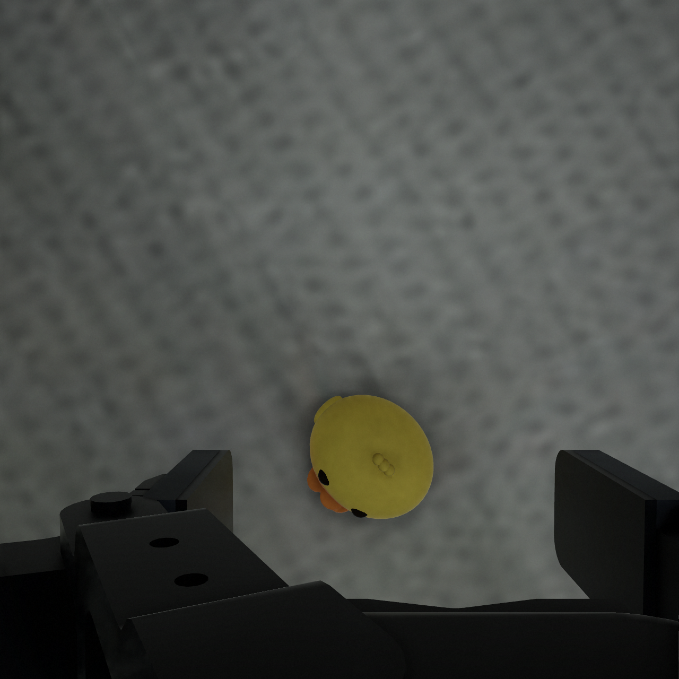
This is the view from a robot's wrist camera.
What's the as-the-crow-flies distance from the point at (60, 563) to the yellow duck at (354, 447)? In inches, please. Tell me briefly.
~3.5 in
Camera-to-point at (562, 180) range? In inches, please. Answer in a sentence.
That's 7.6 in.
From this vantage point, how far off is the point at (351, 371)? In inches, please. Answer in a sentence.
It's roughly 7.7 in from the lens.
